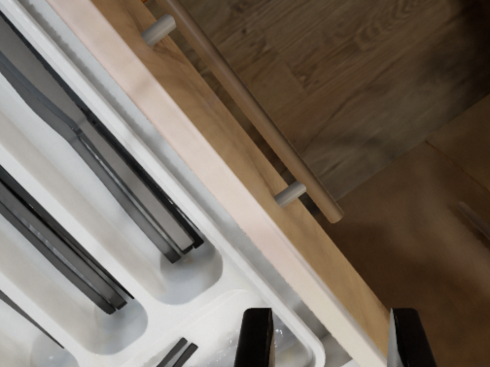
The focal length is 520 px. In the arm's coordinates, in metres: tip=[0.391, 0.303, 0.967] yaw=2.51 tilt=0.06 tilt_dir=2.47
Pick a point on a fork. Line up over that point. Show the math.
Fork: pixel (52, 258)
Where the gripper would land: (278, 54)
Gap right in the picture ≈ -0.173 m
Gap up in the picture ≈ -0.086 m
Picture right, in the arm's axes = (cos(yaw), sin(yaw)) = (cos(2.51), sin(2.51)) = (-0.807, 0.590)
Picture up, in the arm's axes = (-sin(yaw), cos(yaw)) = (-0.590, -0.807)
Move = gap right × picture right + gap up × picture up = -0.173 × (-0.807, 0.590) + (-0.086) × (-0.590, -0.807) = (0.190, -0.033) m
Target = tip + move = (0.391, 0.303) + (0.190, -0.033) = (0.581, 0.270) m
Distance to move = √(0.190² + (-0.033)²) = 0.193 m
Lined up already (within 0.02 m)? 0.193 ≥ 0.02, so no
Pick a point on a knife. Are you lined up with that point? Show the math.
Knife: pixel (192, 231)
Where the gripper would land: (278, 54)
Gap right in the picture ≈ -0.074 m
Gap up in the picture ≈ -0.069 m
Picture right, in the arm's axes = (cos(yaw), sin(yaw)) = (cos(2.51), sin(2.51)) = (-0.807, 0.590)
Picture up, in the arm's axes = (-sin(yaw), cos(yaw)) = (-0.590, -0.807)
Move = gap right × picture right + gap up × picture up = -0.074 × (-0.807, 0.590) + (-0.069) × (-0.590, -0.807) = (0.100, 0.012) m
Target = tip + move = (0.391, 0.303) + (0.100, 0.012) = (0.491, 0.315) m
Distance to move = √(0.100² + 0.012²) = 0.101 m
Lined up (within 0.02 m)? 0.101 ≥ 0.02, so no
